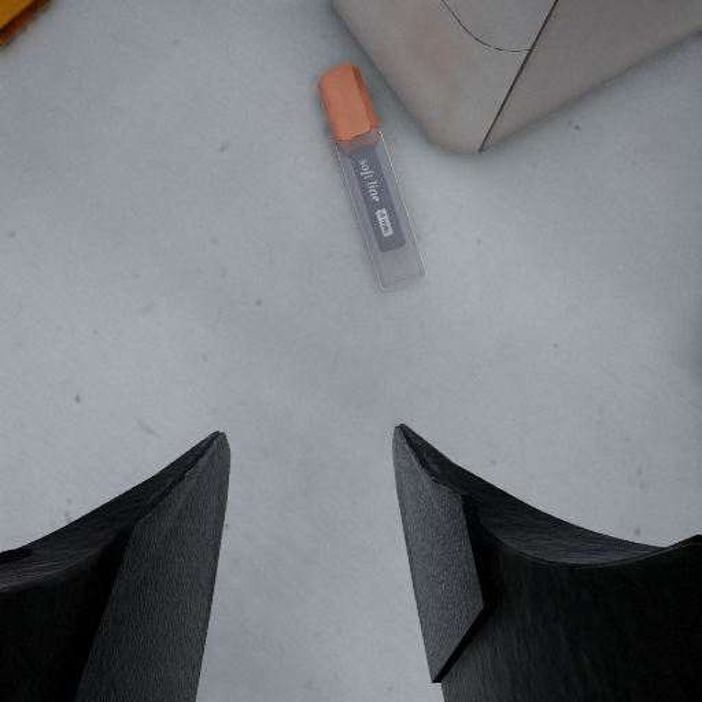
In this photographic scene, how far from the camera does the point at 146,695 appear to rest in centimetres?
8.2

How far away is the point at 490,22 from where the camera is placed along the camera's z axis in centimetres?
19.5

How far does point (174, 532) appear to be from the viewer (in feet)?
0.317

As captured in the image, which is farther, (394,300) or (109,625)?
(394,300)

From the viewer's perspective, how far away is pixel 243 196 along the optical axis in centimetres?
27.3

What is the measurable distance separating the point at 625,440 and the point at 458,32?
8.12 inches

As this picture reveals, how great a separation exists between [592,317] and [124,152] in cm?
26.5

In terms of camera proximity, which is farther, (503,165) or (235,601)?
(503,165)

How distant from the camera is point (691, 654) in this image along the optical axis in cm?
3.3

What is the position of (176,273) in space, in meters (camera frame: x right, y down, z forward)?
(-0.091, -0.040, 0.265)

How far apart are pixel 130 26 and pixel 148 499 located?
301 millimetres

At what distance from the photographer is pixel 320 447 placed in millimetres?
252

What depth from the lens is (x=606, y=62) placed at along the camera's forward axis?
10.34 inches

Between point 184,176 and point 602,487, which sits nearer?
point 602,487

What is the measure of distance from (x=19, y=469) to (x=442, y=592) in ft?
0.762

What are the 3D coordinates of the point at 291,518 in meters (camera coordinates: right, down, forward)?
(-0.029, 0.081, 0.246)

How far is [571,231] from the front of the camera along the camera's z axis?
0.906 ft

